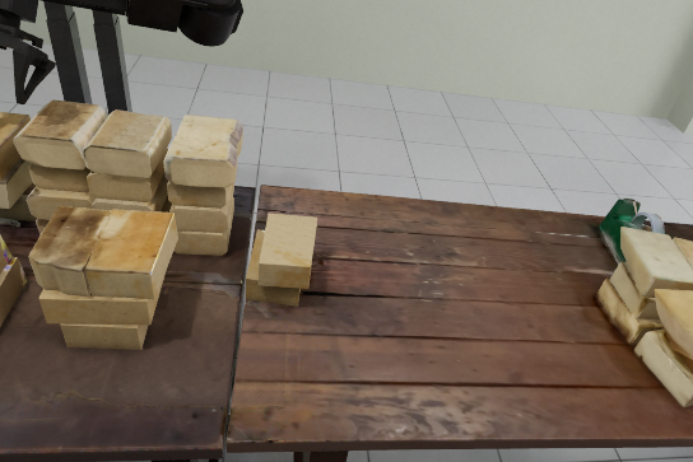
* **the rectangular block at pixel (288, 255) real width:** 8.0 cm
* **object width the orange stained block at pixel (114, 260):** 10.3 cm
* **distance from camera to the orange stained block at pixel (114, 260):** 68.6 cm
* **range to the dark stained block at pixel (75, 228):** 71.9 cm
